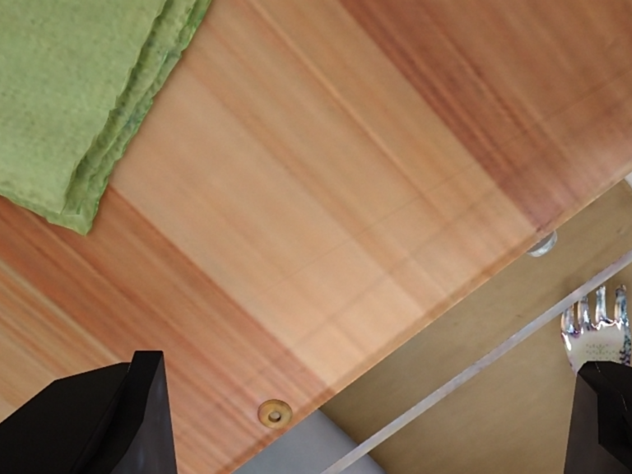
1. Find out if pixel 90,429 is farther than 6 centimetres from the camera
Answer yes or no.
yes
2. What's the range from the camera to pixel 60,232?
16.3 centimetres, roughly.
3. What's the distance to pixel 573,28 from the camera position?
Close to 14.2 centimetres.
4. How much distance separates the camera from pixel 231,34?
Depth: 14.5 centimetres.
5. depth of pixel 58,319
Roughly 17.2 centimetres from the viewpoint.
6. In this picture, how far from the camera is pixel 284,412?
Around 17.8 centimetres.
7. How far is pixel 380,224 from me, looking through this camera?
16.0 centimetres.
